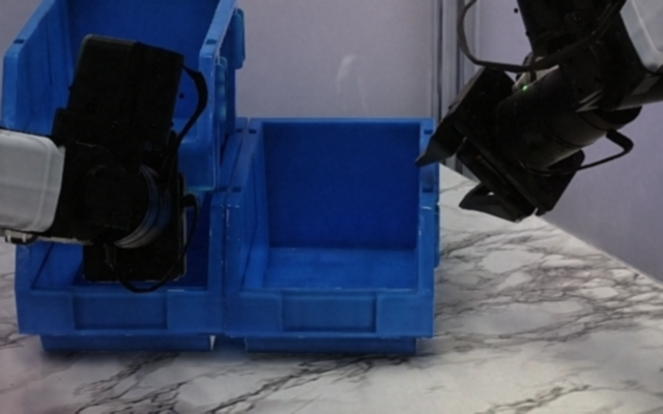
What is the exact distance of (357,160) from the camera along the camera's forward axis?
167.4 centimetres

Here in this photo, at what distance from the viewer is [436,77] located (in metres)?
1.950

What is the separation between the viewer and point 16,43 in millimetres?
1479

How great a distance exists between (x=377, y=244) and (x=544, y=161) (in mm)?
291

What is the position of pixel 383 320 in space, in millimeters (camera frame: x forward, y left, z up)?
(1478, -38, -82)

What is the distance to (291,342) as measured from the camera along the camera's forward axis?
150.5 centimetres

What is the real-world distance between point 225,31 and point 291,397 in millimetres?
281

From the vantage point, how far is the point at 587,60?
1.313 m

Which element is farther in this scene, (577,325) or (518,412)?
(577,325)

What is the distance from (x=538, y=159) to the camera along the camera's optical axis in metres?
1.435

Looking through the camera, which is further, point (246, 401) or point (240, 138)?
point (240, 138)

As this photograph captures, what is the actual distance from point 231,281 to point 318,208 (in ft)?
0.746

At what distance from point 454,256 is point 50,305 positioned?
1.214 feet

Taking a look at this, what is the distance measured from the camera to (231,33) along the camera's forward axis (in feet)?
5.264

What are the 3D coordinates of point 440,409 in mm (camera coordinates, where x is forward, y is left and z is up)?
(1427, -76, -141)

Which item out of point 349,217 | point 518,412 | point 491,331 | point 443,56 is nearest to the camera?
point 518,412

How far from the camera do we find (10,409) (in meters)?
1.436

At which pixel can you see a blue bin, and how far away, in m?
[321, 282], 1.637 m
